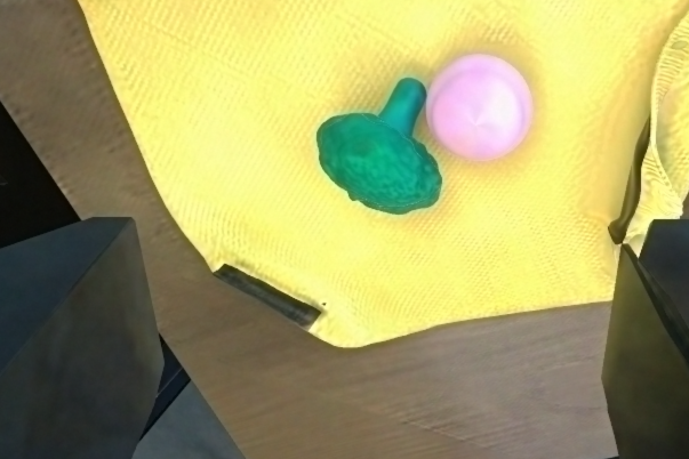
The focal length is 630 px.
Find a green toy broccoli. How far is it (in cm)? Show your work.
Position in the image: (355, 162)
Edges: (320, 161), (421, 143)
Size in the image = sqrt((421 - 320)^2 + (161 - 143)^2) = 103 px
Real size: about 4.1 cm
Distance = focal length * real size / size in the image = 630 * 4.1 / 103 = 25.1 cm
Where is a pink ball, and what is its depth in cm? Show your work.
Position in the image: (493, 120)
Edges: (479, 53), (479, 160)
Size in the image = 160 - 53 = 107 px
Real size: about 4.1 cm
Distance = focal length * real size / size in the image = 630 * 4.1 / 107 = 24.1 cm
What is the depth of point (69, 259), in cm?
6.3
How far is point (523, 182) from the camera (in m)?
0.280
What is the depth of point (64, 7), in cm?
29.3
